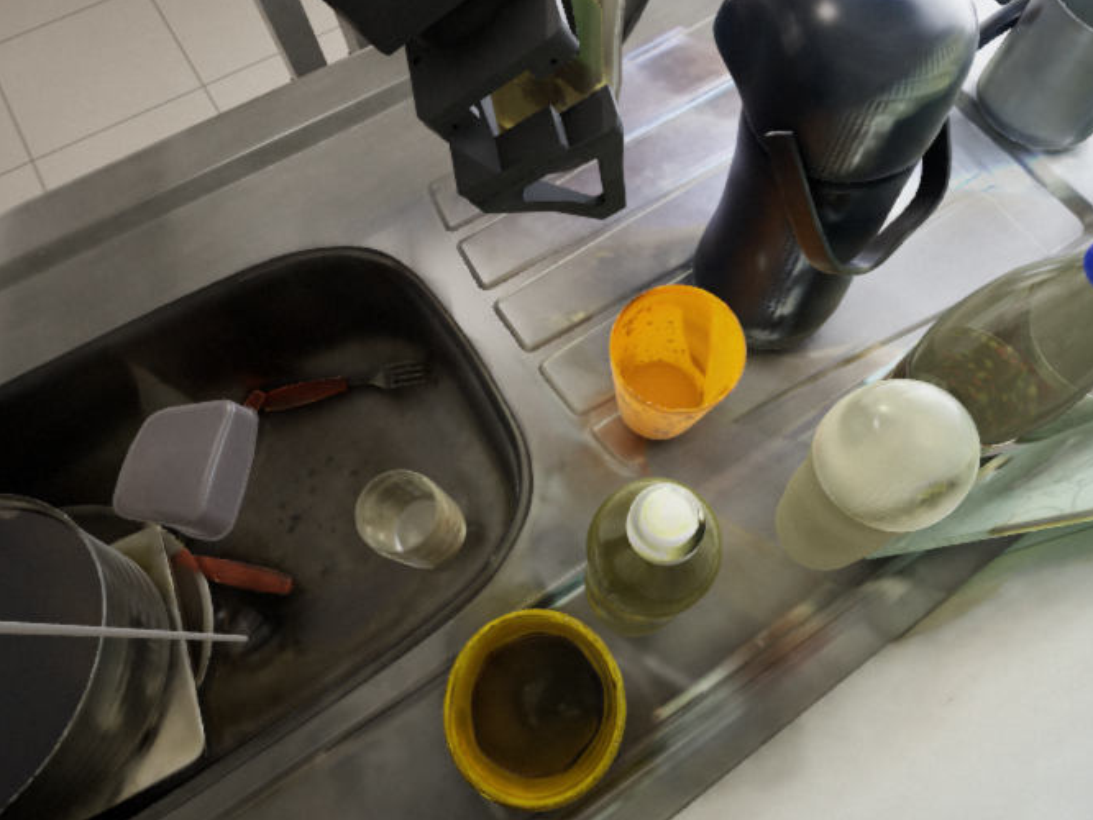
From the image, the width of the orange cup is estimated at 9.1 cm.
